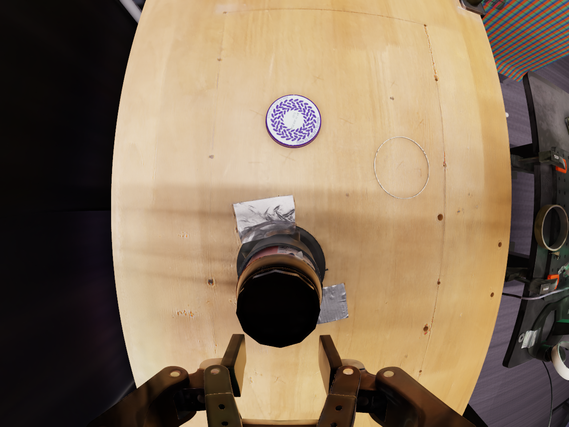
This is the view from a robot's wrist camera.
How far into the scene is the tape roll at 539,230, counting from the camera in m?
0.308 meters
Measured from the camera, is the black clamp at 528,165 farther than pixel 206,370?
yep
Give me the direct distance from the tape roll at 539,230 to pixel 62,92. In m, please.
0.978 meters
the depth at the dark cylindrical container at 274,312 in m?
0.183 meters
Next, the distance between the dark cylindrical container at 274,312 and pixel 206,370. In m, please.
0.084 meters
